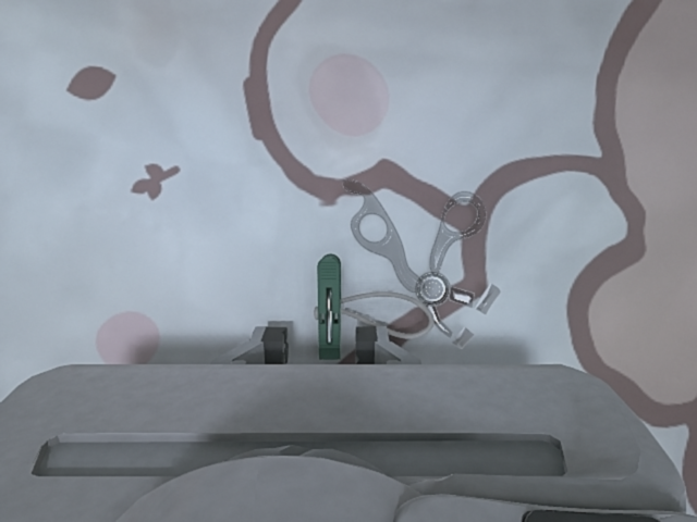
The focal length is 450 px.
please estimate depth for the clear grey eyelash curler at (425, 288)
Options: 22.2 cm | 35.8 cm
22.2 cm
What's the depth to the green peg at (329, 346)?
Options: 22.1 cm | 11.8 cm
22.1 cm
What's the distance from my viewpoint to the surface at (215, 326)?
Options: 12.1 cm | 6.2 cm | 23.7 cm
23.7 cm
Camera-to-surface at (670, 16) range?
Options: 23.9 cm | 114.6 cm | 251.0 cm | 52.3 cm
23.9 cm
